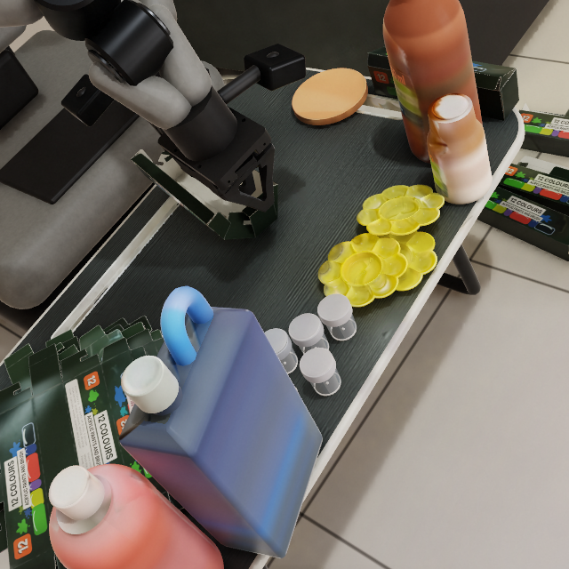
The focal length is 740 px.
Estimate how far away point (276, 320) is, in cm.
70.2
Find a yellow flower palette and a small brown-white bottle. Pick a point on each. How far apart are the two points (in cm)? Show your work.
Yellow flower palette: pixel (348, 274), depth ≈ 69.5 cm
Small brown-white bottle: pixel (455, 177), depth ≈ 68.7 cm
Offset in the image plane ≈ 13.3 cm
Depth offset = 69.5 − 68.7 = 0.8 cm
Total distance = √(offset in the image plane² + depth offset²) = √(13.3² + 0.8²) = 13.3 cm
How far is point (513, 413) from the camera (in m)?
0.84
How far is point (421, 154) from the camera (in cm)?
75.3
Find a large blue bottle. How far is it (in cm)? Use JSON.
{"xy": [237, 478], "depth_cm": 47.5}
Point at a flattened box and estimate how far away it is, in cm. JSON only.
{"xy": [20, 364], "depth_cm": 75.1}
